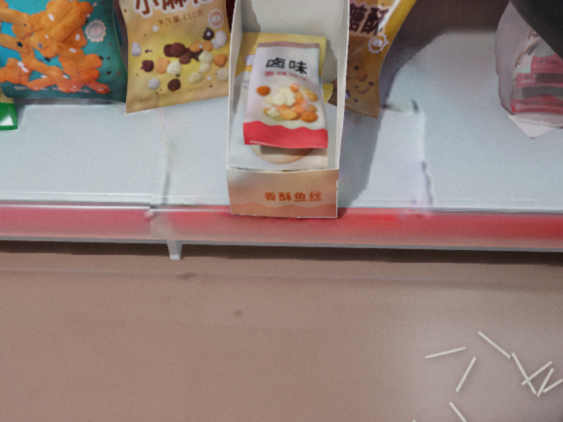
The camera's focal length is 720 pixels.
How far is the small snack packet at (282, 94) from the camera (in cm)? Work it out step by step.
Actual span: about 7.0 cm
Endpoints: (248, 94), (321, 94)
Span in the image = 321 - 248 = 73 px
Distance = focal length * actual span / span in the image = 720 * 7.0 / 73 = 69.0 cm
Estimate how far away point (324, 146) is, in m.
0.641
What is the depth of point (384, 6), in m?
0.765
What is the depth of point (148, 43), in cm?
76.8
